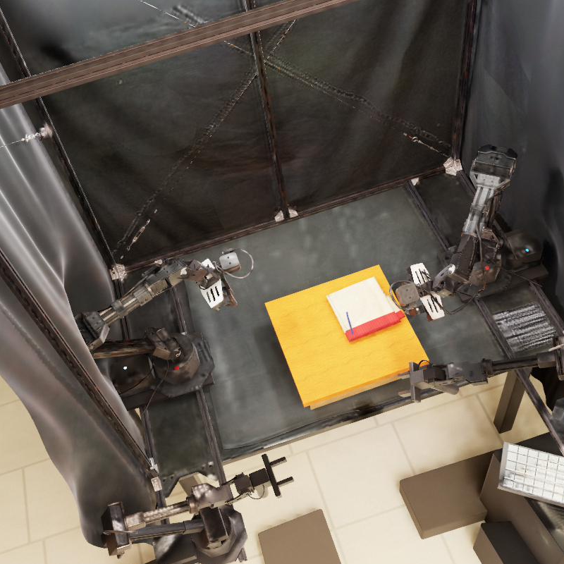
closer to camera (the spot at 131,537 vs the spot at 199,72): The spot at 131,537.
distance the spot at 213,361 to the wooden platform near 311,330: 1 ft.
3D distance between the spot at 131,537 and the cloth near 366,304: 3 ft.
the spot at 259,244/the cloth near 366,304 closer to camera: The cloth near 366,304.
